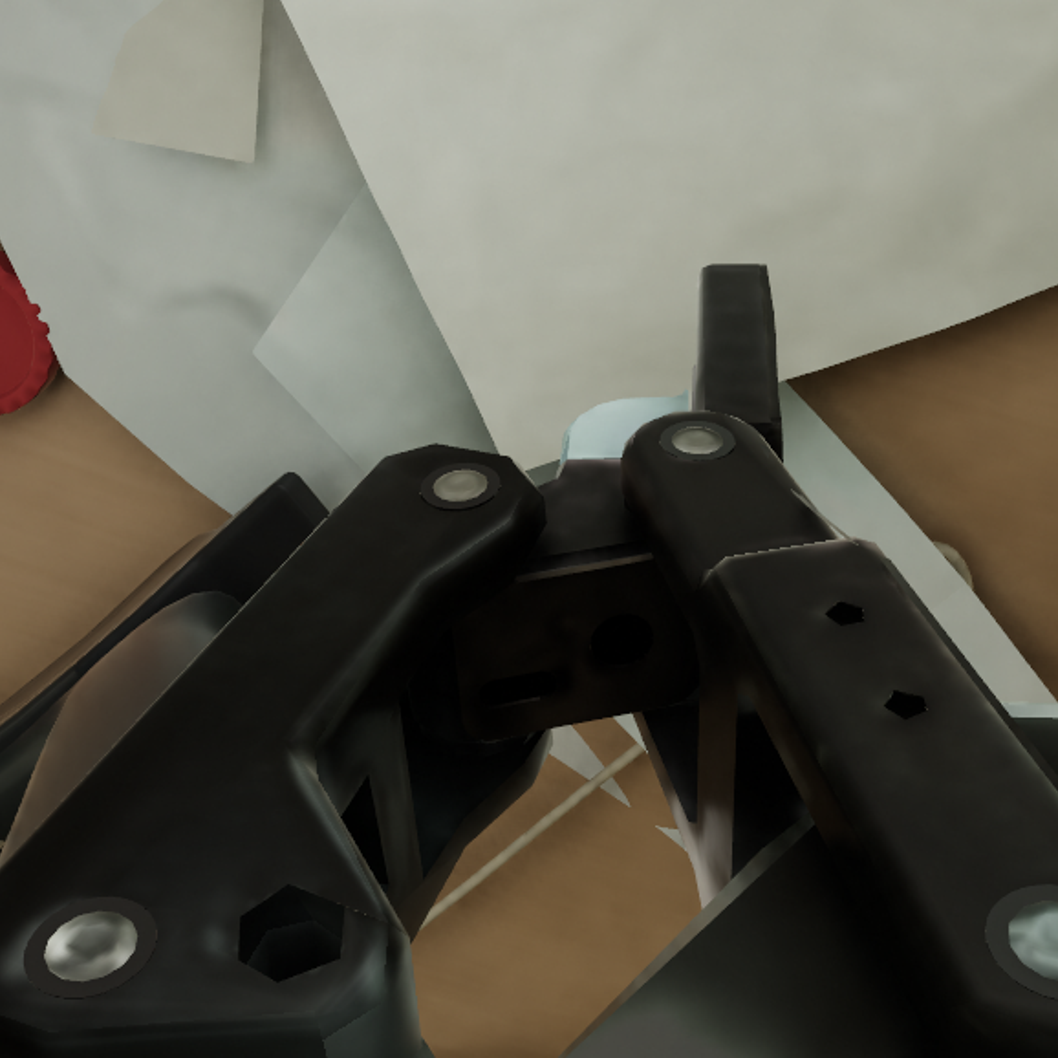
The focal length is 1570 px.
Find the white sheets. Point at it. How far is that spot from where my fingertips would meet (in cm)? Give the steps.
Where the fingertips would meet: pixel (966, 334), depth: about 17.0 cm
White sheets: pixel (161, 64), depth: about 26.4 cm
Forward = object depth - fingertip depth = 26.4 - 17.0 = 9.4 cm
Right of the fingertips: about -11.6 cm
Down from the fingertips: about -4.7 cm
Distance = sqrt(forward^2 + right^2 + down^2) = sqrt(9.4^2 + (-11.6)^2 + (-4.7)^2) = 15.7 cm
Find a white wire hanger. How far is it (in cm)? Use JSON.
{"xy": [517, 848], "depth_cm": 31.1}
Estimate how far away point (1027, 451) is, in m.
0.278
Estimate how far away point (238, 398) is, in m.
0.287
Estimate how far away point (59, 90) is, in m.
0.267
